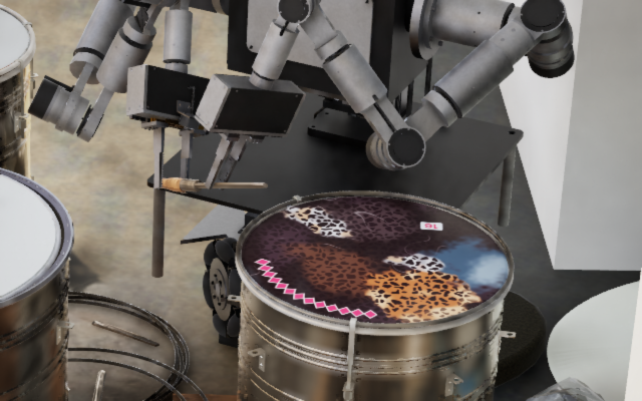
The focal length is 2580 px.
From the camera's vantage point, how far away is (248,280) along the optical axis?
3784mm

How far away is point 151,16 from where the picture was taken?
4082mm

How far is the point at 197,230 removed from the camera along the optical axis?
4559 millimetres

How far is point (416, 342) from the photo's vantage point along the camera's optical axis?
3.721 meters

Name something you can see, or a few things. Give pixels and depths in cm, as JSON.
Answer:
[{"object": "patterned drumhead", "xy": [297, 272], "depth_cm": 381.8}, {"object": "file", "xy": [197, 186], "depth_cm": 399.2}]

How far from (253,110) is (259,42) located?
1.073 feet

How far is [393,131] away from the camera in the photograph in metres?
3.922

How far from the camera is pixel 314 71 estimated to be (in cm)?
418.5

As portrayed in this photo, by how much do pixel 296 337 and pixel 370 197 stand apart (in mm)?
373

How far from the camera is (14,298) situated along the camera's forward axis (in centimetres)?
366.4

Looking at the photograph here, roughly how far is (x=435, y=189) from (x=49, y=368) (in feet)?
2.749

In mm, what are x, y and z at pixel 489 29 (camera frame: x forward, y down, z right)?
(4081, -270, 266)

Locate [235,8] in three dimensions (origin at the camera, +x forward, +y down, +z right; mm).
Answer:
(4196, -312, -139)

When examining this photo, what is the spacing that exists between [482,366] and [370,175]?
0.634 meters

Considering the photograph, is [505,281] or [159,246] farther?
[159,246]

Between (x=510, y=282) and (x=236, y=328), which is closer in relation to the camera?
(x=510, y=282)

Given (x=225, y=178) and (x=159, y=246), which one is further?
(x=159, y=246)

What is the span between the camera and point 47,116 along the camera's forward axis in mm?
4179
